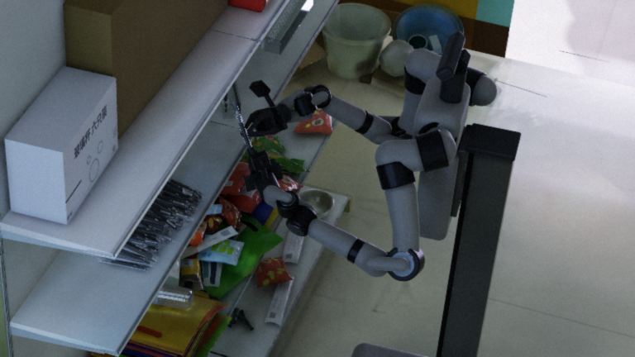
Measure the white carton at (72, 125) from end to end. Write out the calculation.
Physical size ≈ 37.0 cm
Opposite edges: (15, 212), (106, 75)
Size in pixels = √((106 − 15)² + (212 − 75)²) = 164 px
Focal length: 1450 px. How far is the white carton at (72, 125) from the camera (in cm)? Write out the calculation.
Depth = focal length × physical size ÷ size in pixels = 1450 × 37.0 ÷ 164 = 327.1 cm
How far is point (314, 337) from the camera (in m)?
4.83
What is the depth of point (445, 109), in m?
3.62
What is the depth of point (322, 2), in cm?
454.4
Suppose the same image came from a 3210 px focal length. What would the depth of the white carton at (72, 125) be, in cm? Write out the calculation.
Depth = focal length × physical size ÷ size in pixels = 3210 × 37.0 ÷ 164 = 724.2 cm
